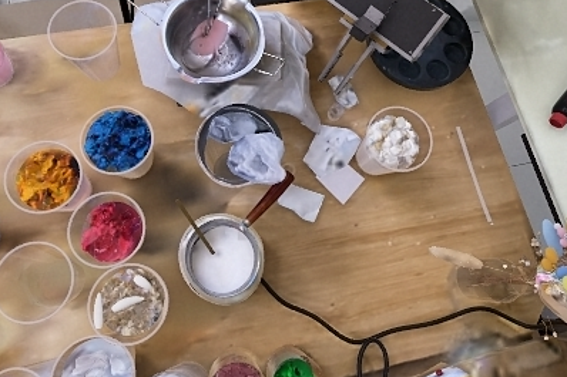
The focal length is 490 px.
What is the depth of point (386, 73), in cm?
82.5
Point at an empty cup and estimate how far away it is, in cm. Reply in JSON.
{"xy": [47, 276], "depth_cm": 69.0}
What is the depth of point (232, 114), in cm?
59.5
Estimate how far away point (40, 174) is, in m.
0.629
